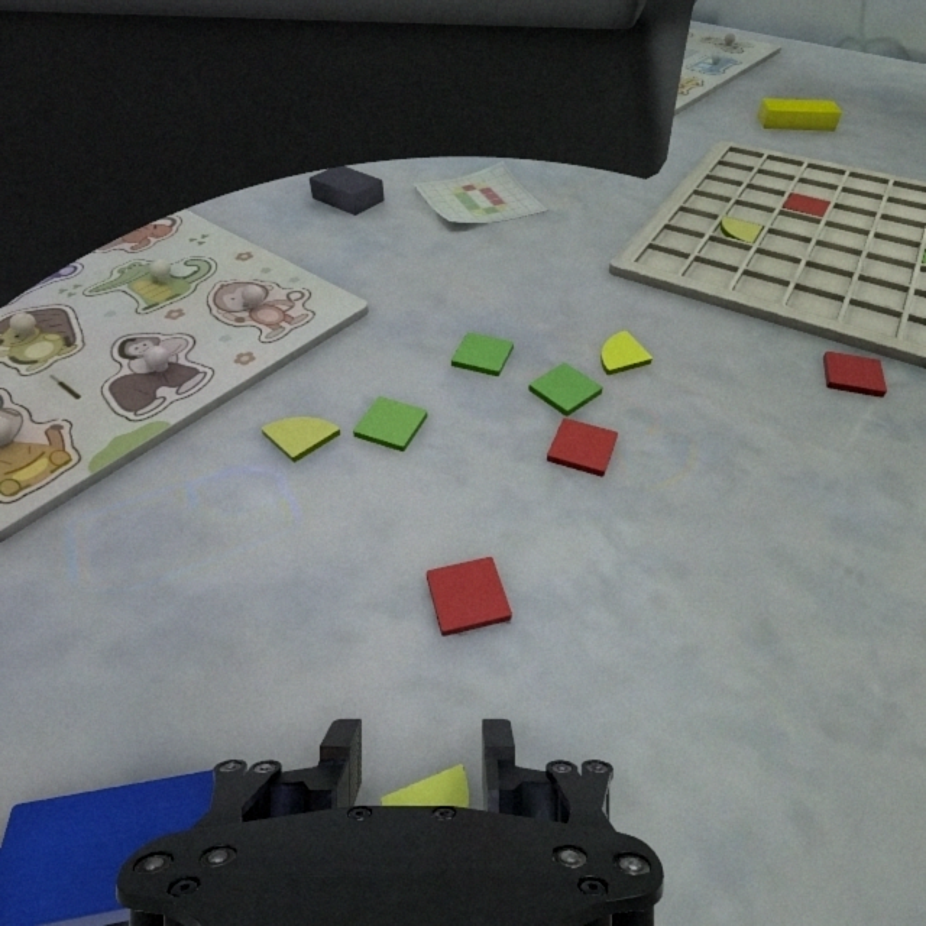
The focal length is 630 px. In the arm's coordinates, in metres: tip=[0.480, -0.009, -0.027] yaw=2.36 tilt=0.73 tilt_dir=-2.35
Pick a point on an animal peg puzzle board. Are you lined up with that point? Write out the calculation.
Animal peg puzzle board: at (86, 407)
Going straight down, the gripper lands at: (424, 780)
Offset right in the image ≈ -0.163 m
Offset up in the image ≈ 0.159 m
Image right, in the arm's axes = (cos(yaw), sin(yaw)) = (cos(2.36), sin(2.36)) = (-0.710, 0.704)
Image up, in the arm's axes = (-sin(yaw), cos(yaw)) = (-0.704, -0.710)
Move = offset right × image right + offset up × image up = -0.163 × (-0.710, 0.704) + 0.159 × (-0.704, -0.710) = (0.004, -0.228) m
Target = tip + move = (0.480, -0.009) + (0.004, -0.228) = (0.484, -0.237) m
Distance to move = √(0.004² + (-0.228)²) = 0.228 m
Lined up (within 0.02 m)? 0.228 ≥ 0.02, so no
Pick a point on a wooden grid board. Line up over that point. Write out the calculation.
Wooden grid board: at (851, 266)
Going straight down, the gripper lands at: (424, 780)
Offset right in the image ≈ 0.244 m
Offset up in the image ≈ 0.286 m
Image right, in the arm's axes = (cos(yaw), sin(yaw)) = (cos(2.36), sin(2.36)) = (-0.710, 0.704)
Image up, in the arm's axes = (-sin(yaw), cos(yaw)) = (-0.704, -0.710)
Move = offset right × image right + offset up × image up = 0.244 × (-0.710, 0.704) + 0.286 × (-0.704, -0.710) = (-0.375, -0.031) m
Target = tip + move = (0.480, -0.009) + (-0.375, -0.031) = (0.105, -0.040) m
Distance to move = √((-0.375)² + (-0.031)²) = 0.376 m
Lined up already (within 0.02 m)? 0.376 ≥ 0.02, so no
